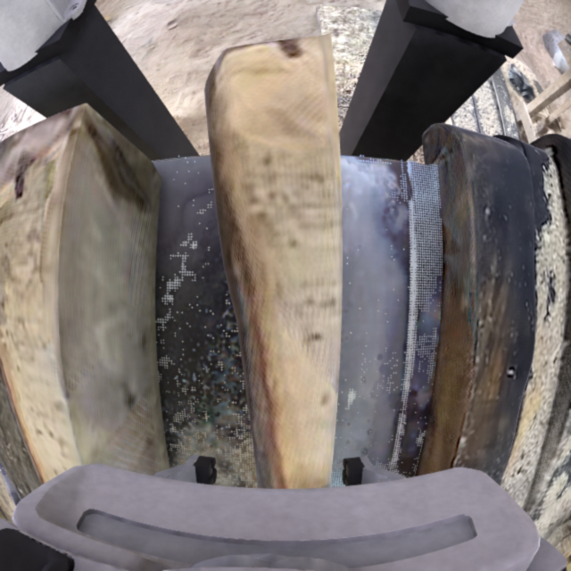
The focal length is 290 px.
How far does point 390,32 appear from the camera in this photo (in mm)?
298

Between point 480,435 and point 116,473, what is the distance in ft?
0.835

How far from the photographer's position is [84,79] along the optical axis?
0.293 m

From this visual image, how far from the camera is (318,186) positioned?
0.119m

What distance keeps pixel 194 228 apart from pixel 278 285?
0.137 meters

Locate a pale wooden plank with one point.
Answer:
(302, 276)

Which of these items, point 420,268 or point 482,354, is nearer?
point 482,354

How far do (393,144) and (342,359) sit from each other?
518 mm

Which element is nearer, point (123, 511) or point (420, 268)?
point (123, 511)

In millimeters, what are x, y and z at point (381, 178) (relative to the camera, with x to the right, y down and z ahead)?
(80, -89, 226)

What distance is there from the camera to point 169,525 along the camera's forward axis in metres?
0.074

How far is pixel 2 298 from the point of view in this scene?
11.4 cm

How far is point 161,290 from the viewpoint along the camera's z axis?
0.747 ft

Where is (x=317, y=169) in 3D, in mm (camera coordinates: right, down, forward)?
(14, -50, 119)

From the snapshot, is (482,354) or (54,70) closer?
(482,354)

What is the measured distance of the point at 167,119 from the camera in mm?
627

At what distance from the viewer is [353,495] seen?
99 mm

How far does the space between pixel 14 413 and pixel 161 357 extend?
0.132 meters
